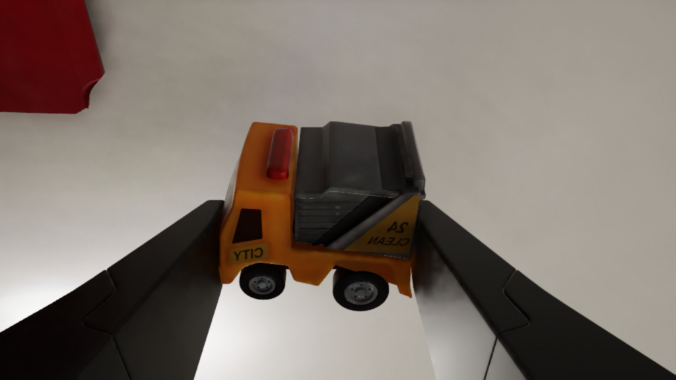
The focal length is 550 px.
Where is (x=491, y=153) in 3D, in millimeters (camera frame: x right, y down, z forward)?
(59, -14, 212)

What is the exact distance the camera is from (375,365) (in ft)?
0.97

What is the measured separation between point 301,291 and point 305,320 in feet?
0.07

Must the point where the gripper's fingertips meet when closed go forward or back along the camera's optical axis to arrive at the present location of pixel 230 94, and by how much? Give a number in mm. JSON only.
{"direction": "forward", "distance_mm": 69}

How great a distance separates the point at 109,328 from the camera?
7.4 centimetres

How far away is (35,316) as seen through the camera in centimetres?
7.7

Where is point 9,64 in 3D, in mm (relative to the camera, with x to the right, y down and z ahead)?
(-104, -39, 175)

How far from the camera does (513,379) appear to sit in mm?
69

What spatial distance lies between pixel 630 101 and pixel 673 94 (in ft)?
0.05

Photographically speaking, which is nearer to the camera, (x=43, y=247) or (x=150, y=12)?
(x=150, y=12)

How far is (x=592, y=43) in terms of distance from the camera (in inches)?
7.27

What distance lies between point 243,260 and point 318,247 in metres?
0.02

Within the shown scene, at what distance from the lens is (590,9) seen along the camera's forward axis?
177 millimetres

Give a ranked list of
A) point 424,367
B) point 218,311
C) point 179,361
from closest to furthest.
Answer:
1. point 179,361
2. point 218,311
3. point 424,367

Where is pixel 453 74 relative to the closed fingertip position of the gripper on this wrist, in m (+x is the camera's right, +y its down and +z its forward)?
(0.043, -0.045, 0.065)

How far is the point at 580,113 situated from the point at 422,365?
16.1 centimetres

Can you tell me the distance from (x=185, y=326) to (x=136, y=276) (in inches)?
0.65

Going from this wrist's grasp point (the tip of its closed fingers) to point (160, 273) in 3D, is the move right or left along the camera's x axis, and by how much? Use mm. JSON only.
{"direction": "left", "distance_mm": 25}

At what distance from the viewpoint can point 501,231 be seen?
0.24 metres

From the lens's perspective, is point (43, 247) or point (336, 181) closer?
point (336, 181)

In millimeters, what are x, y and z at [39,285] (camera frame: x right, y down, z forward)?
(-138, 44, 256)

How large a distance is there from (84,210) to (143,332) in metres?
0.17

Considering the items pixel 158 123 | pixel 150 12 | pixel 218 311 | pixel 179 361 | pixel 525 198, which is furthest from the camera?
pixel 218 311

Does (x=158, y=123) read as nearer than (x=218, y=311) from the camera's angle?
Yes

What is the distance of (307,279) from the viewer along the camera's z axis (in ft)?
0.39

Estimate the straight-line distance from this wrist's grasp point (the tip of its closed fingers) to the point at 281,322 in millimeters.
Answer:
161

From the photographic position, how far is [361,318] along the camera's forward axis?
0.894 feet
